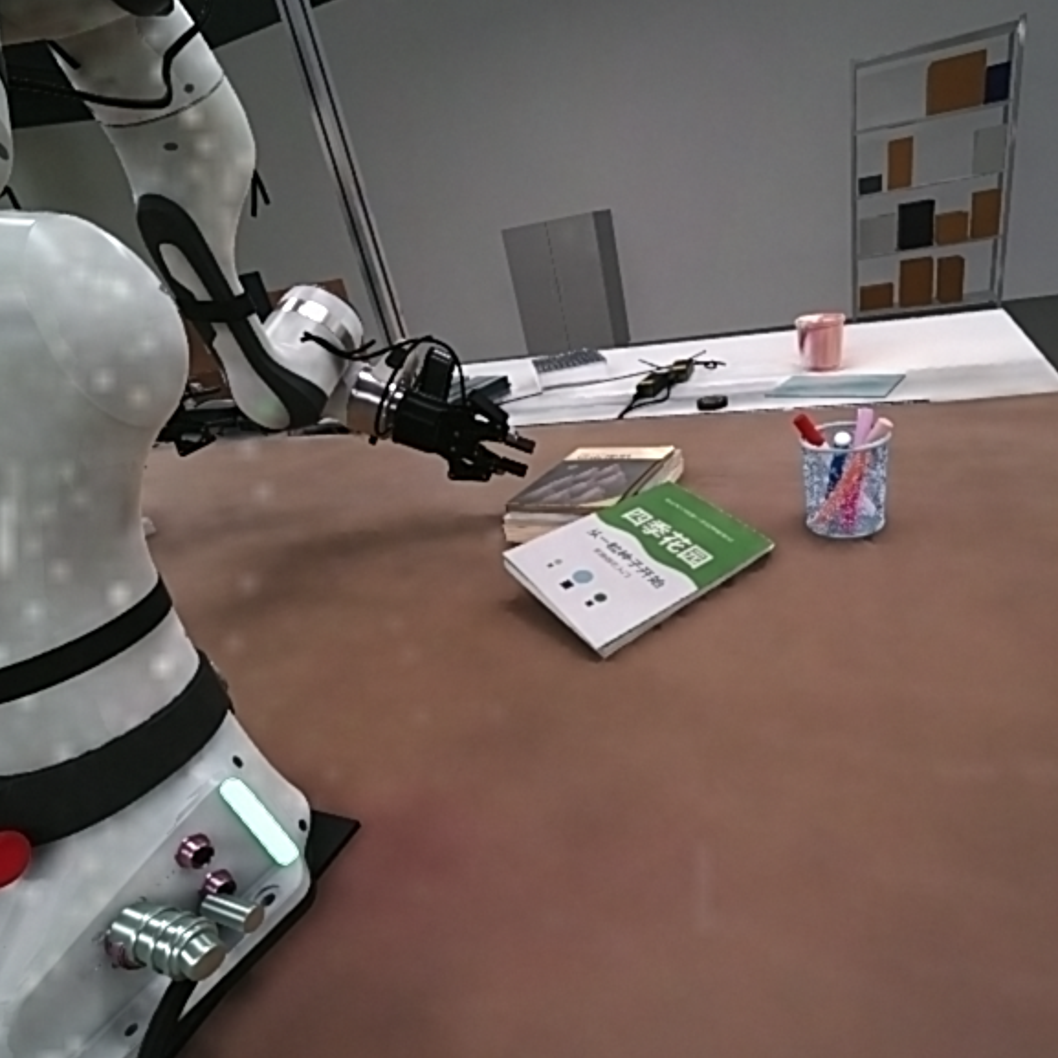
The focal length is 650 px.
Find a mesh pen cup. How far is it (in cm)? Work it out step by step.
Position in the image: (833, 530)
Opposite edges: (804, 487), (885, 485)
Size in the image = √((885 - 804)² + (487 - 485)²) = 81 px
True size ≈ 8.9 cm
Depth = focal length · true size / size in the image = 650 · 8.9 / 81 = 71.4 cm
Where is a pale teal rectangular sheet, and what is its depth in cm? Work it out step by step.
Position in the image: (824, 389)
Opposite edges: (777, 385), (896, 385)
Size in the image = 896 - 777 = 119 px
True size ≈ 22.2 cm
Depth = focal length · true size / size in the image = 650 · 22.2 / 119 = 121.3 cm
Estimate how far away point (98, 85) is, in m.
0.499
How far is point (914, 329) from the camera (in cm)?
155.9
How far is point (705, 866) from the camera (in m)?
0.380
